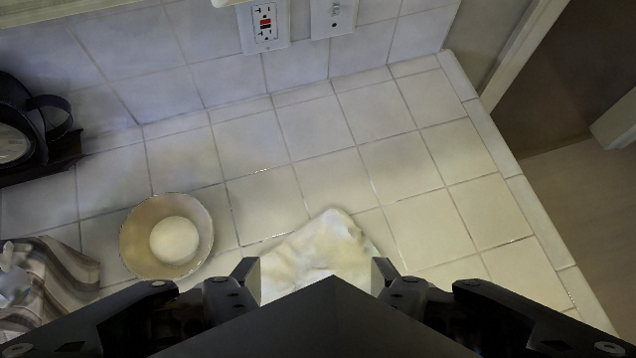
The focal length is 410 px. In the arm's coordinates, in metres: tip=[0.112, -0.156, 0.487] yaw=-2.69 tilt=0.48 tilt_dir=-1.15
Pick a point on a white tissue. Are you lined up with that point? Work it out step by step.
White tissue: pixel (7, 261)
Going straight down, the gripper lands at: (313, 338)
Error right in the image ~ -0.341 m
Error up in the image ~ 0.073 m
Image right, in the arm's axes = (cos(yaw), sin(yaw)) = (cos(-2.69), sin(-2.69)) = (-0.900, -0.436)
Image up, in the arm's axes = (-sin(yaw), cos(yaw)) = (0.436, -0.900)
Move = error right * image right + error up * image up = -0.341 * (-0.900, -0.436) + 0.073 * (0.436, -0.900) = (0.339, 0.083) m
Goal = tip + move = (0.112, -0.156) + (0.339, 0.083) = (0.451, -0.073) m
Distance to move = sqrt(0.339**2 + 0.083**2) = 0.349 m
Lined up (within 0.02 m)? 0.349 >= 0.02, so no
